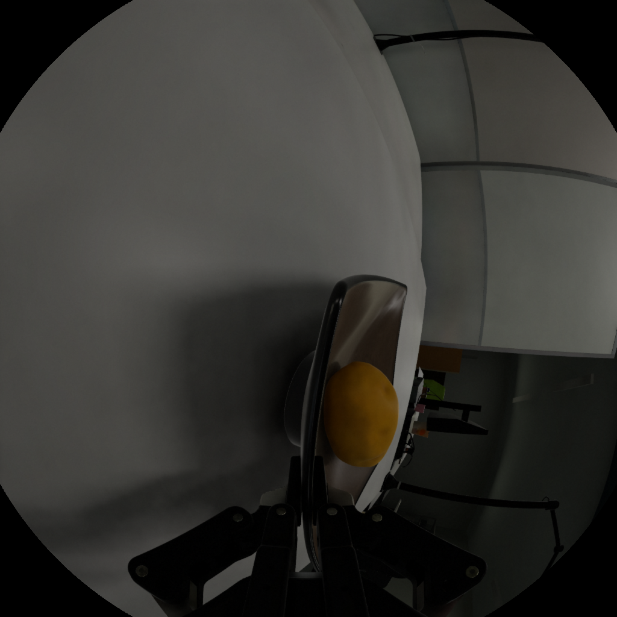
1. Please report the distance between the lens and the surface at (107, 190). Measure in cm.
I'd say 6.9cm.
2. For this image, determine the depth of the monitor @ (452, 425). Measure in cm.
Somewhere near 92.5cm.
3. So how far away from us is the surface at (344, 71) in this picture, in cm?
Its depth is about 24.1cm.
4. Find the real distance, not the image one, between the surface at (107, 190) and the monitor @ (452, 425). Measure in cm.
~129.7cm
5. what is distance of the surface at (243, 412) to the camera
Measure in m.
Roughly 0.147m.
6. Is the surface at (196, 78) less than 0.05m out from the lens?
nope
